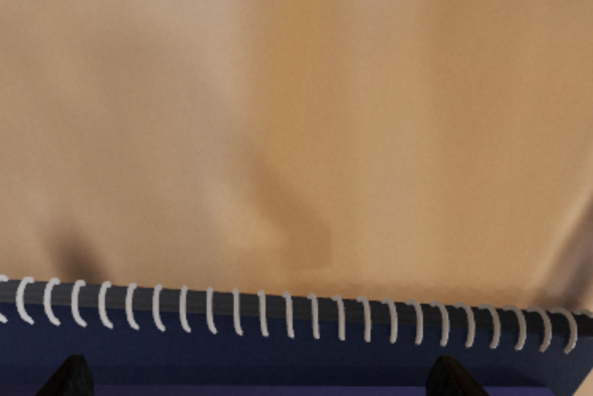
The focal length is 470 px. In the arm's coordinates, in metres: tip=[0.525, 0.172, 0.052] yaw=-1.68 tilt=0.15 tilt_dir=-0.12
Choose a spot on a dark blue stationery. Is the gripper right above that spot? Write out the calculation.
Dark blue stationery: at (11, 326)
Spot straight below the gripper: (255, 286)
Offset right in the picture ≈ -0.078 m
Offset up in the picture ≈ -0.008 m
Picture right, in the arm's axes = (cos(yaw), sin(yaw)) = (cos(-1.68), sin(-1.68)) = (-0.109, -0.994)
Picture up, in the arm's axes = (-sin(yaw), cos(yaw)) = (0.994, -0.109)
Move = offset right * picture right + offset up * picture up = -0.078 * (-0.109, -0.994) + (-0.008) * (0.994, -0.109) = (0.001, 0.078) m
Target = tip + move = (0.525, 0.172) + (0.001, 0.078) = (0.526, 0.250) m
Length of the move = sqrt(0.001^2 + 0.078^2) = 0.078 m
Lined up (within 0.02 m)? 0.078 >= 0.02, so no
